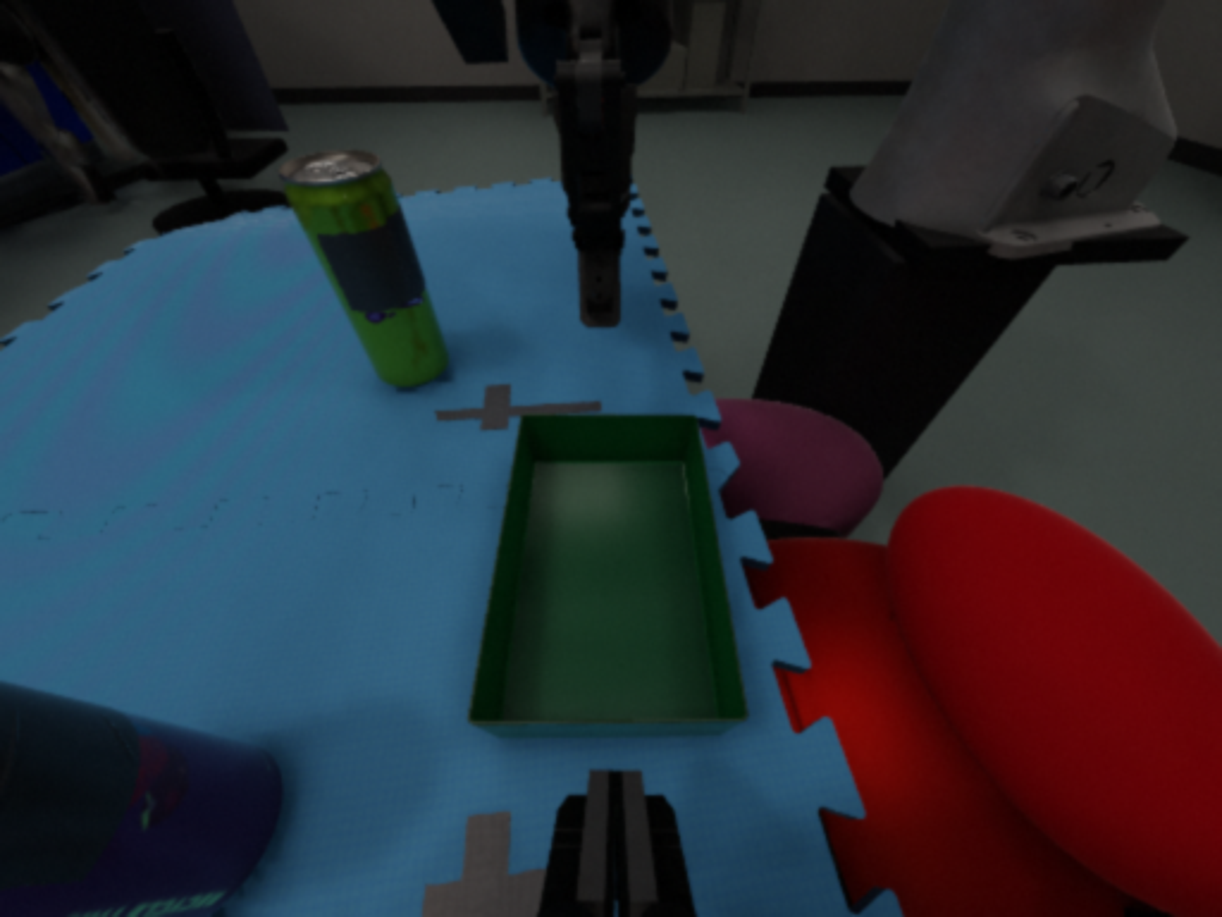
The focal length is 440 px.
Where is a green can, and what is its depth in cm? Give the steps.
Position in the image: (399, 335)
Edges: (332, 285), (412, 245)
Span in the image = sqrt((412 - 332)^2 + (285 - 245)^2) = 89 px
True span ≈ 5.6 cm
Distance from the camera = focal length * true span / span in the image = 440 * 5.6 / 89 = 27.7 cm
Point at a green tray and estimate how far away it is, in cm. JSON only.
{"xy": [609, 493], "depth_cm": 27.9}
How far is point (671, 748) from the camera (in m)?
0.193
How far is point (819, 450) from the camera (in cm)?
39.9
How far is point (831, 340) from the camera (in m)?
0.421
